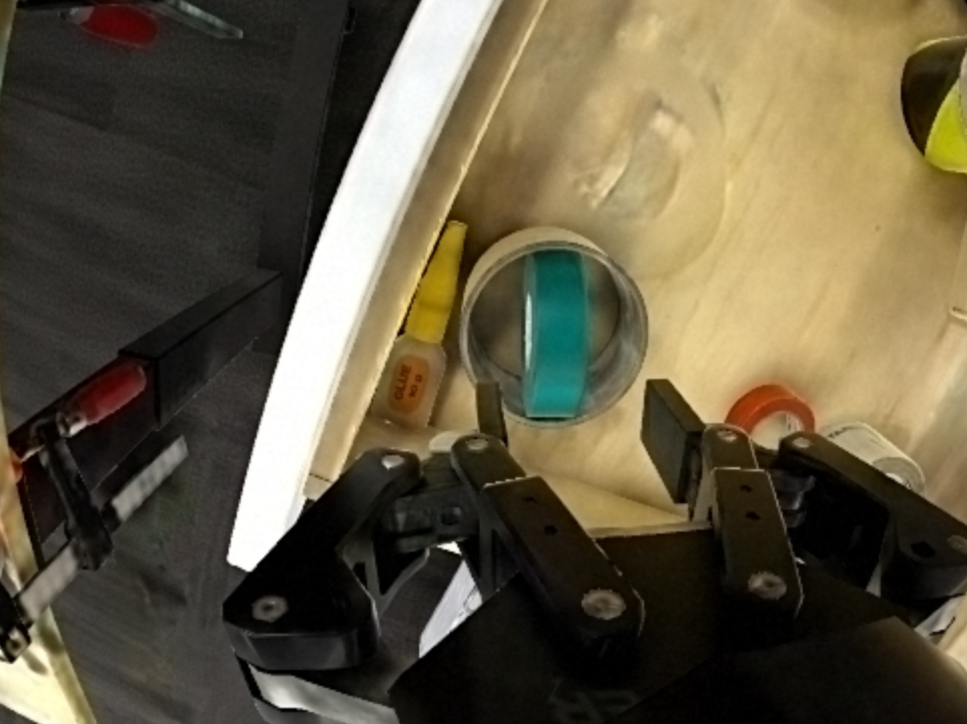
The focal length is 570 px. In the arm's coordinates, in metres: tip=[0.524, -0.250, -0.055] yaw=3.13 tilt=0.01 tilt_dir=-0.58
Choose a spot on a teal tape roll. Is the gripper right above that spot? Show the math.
Teal tape roll: pixel (546, 291)
Where the gripper would land: (558, 364)
Gap right in the picture ≈ -0.003 m
Gap up in the picture ≈ 0.026 m
Picture right, in the arm's axes = (cos(yaw), sin(yaw)) = (cos(3.13), sin(3.13)) = (-1.000, 0.012)
Picture up, in the arm's axes = (-sin(yaw), cos(yaw)) = (-0.012, -1.000)
Move = gap right · picture right + gap up · picture up = -0.003 · (-1.000, 0.012) + 0.026 · (-0.012, -1.000) = (0.003, -0.026) m
New position = tip + move = (0.524, -0.250) + (0.003, -0.026) = (0.527, -0.276) m
Distance to move = √(0.003² + (-0.026)²) = 0.026 m
Lined up (within 0.02 m)? 0.026 ≥ 0.02, so no
